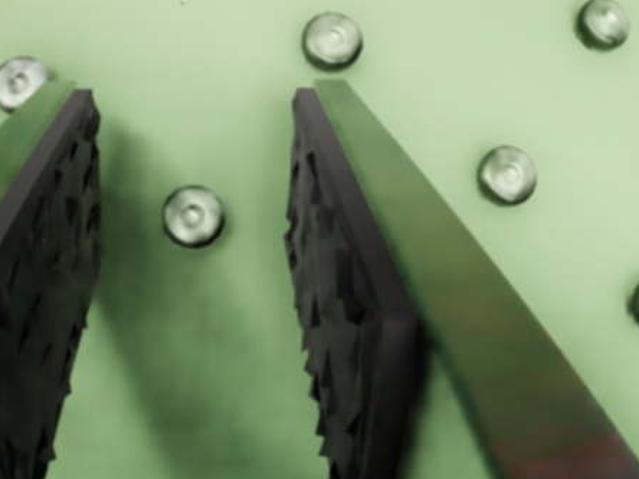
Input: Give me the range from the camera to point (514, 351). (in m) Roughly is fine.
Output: Around 0.04 m.
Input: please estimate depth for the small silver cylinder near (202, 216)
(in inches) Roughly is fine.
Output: It's about 4 in away.
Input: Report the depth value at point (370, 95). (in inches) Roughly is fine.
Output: Maybe 4 in.
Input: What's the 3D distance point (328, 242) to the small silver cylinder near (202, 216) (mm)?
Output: Close to 42 mm.
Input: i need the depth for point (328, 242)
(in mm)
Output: 61 mm from the camera.
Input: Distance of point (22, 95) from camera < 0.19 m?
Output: Yes
